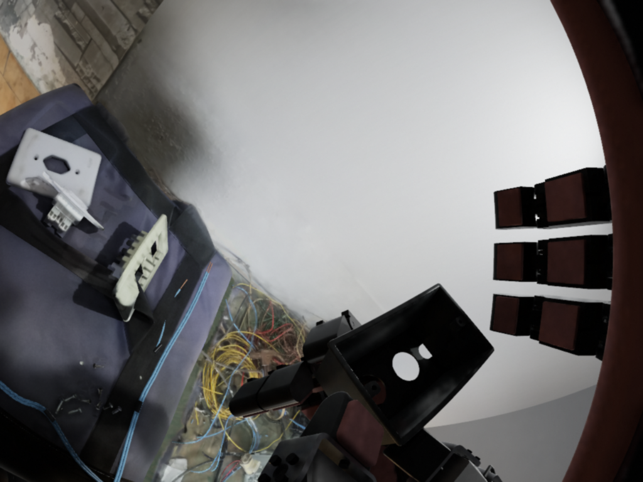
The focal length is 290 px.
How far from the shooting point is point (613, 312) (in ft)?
0.03

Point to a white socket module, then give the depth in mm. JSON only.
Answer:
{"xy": [68, 201], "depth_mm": 232}

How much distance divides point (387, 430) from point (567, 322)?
10.9 cm

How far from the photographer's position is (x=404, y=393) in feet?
0.57

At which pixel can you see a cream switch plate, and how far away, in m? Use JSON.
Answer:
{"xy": [139, 249], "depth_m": 0.269}

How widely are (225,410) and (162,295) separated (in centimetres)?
51.6

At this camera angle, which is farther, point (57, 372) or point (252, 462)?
point (252, 462)

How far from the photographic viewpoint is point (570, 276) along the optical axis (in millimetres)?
119

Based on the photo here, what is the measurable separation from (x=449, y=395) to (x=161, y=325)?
12.76 inches

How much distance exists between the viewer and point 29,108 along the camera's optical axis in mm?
221

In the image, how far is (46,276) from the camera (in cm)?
21.1

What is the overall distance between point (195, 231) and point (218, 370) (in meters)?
0.45

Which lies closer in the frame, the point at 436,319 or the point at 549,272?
the point at 549,272

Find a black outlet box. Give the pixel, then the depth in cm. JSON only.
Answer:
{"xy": [447, 372], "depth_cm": 18.8}

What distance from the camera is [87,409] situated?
0.651 ft

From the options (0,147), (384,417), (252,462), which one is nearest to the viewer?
(384,417)

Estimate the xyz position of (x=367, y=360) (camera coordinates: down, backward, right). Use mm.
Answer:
(80, -186, 31)

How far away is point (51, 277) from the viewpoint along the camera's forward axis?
21.7 cm

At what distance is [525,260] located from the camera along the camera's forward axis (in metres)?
0.16

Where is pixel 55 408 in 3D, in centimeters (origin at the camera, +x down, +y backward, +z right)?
(16.4, -16.9, -26.0)
